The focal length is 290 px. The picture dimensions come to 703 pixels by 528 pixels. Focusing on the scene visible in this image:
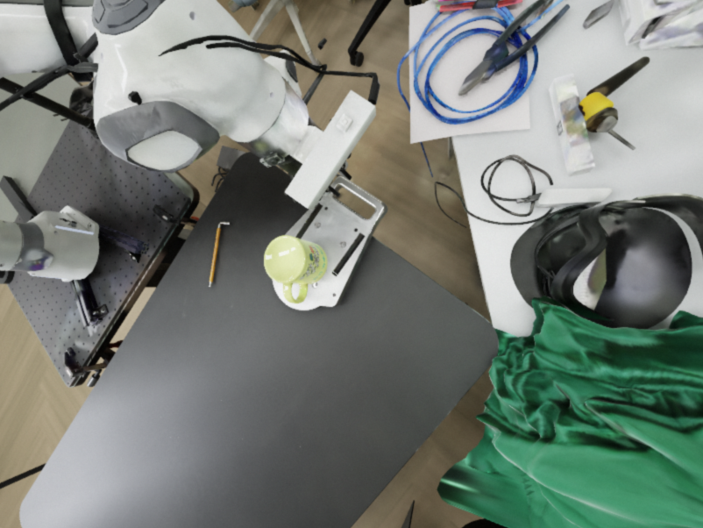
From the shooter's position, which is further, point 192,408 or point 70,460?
point 70,460

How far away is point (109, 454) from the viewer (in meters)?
0.759

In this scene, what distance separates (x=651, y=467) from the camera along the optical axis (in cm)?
33.7

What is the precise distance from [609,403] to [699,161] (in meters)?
0.395

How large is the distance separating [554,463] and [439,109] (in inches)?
23.09

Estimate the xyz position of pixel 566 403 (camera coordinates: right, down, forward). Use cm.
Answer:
(28.9, 18.6, 41.1)

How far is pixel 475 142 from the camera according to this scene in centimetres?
55.5

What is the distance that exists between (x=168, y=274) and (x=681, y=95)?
3.482 ft

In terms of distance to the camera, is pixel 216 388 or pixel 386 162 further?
pixel 386 162

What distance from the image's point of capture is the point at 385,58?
4.641ft

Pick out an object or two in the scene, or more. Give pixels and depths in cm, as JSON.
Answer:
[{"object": "yellow mug", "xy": [287, 252], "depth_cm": 50.6}, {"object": "pliers", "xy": [494, 53], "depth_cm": 53.5}]

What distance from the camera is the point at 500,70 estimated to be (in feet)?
1.801

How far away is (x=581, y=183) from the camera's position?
499 mm

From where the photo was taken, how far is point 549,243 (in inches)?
19.64

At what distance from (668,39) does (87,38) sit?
2.576ft

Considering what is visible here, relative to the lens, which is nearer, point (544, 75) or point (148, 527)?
point (544, 75)

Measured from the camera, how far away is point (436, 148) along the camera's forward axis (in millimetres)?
1308

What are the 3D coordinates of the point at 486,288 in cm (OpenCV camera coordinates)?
(23.9, 4.3, 53.2)
